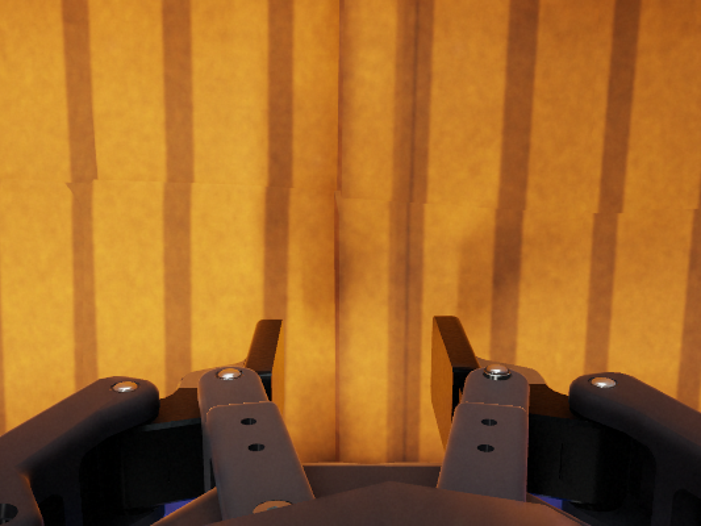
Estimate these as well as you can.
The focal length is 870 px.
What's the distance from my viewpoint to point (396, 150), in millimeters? roughly 221 mm
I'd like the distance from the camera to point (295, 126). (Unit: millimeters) roughly 223 mm
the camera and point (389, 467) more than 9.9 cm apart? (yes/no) yes
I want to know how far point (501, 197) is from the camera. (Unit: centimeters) roughly 22.4 cm
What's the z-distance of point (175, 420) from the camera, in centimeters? roughly 15.6 cm
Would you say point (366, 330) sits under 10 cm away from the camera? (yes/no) no
